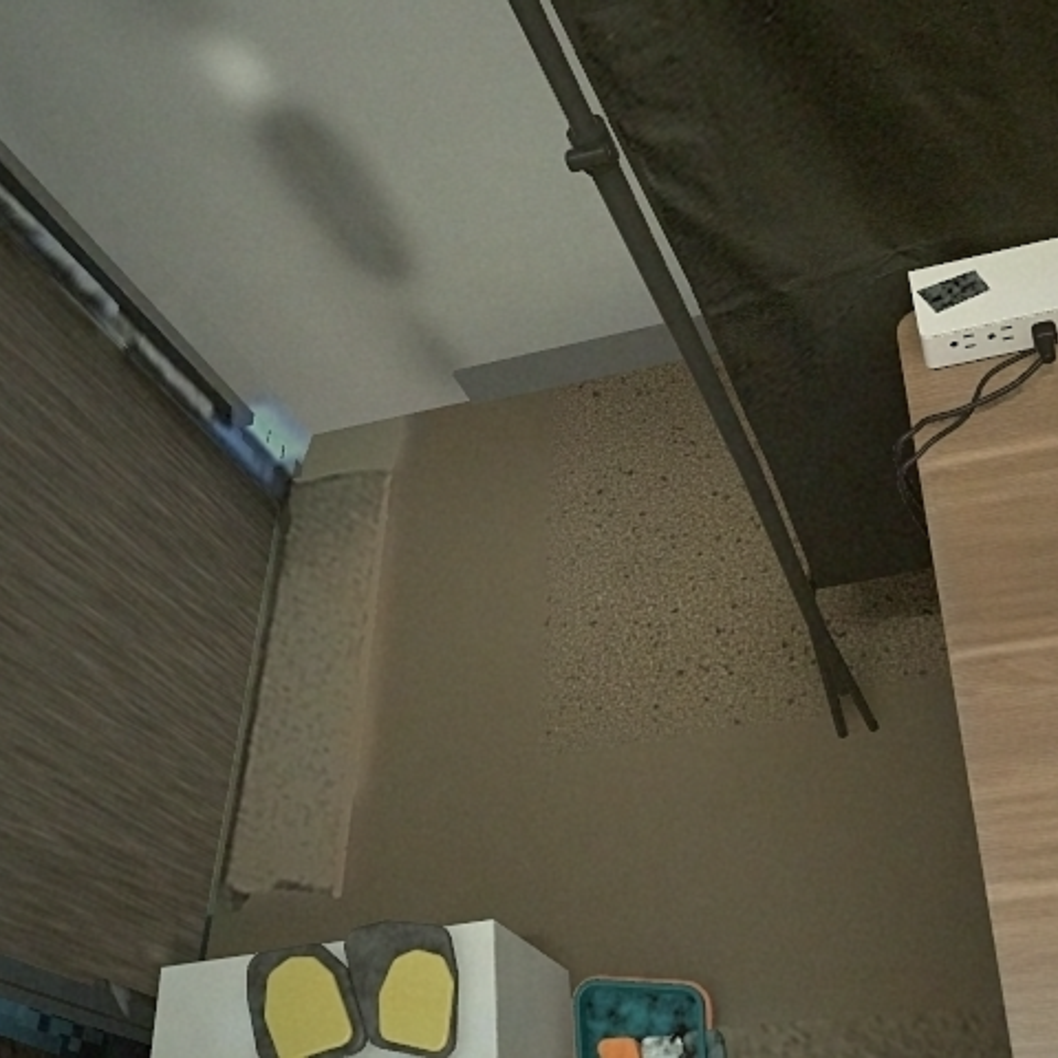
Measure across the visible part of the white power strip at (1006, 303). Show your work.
True size ≈ 8.5 cm
Edges: (995, 251), (1018, 352)
Apparent size = √((1018 - 995)² + (352 - 251)²) = 104 px
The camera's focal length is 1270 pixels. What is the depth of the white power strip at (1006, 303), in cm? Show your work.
Depth = focal length · true size / apparent size = 1270 · 8.5 / 104 = 103.8 cm
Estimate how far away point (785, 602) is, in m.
1.97
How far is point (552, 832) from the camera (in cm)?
188.7
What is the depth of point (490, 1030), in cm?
148.1
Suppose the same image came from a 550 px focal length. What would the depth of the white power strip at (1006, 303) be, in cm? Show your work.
Depth = focal length · true size / apparent size = 550 · 8.5 / 104 = 45.0 cm
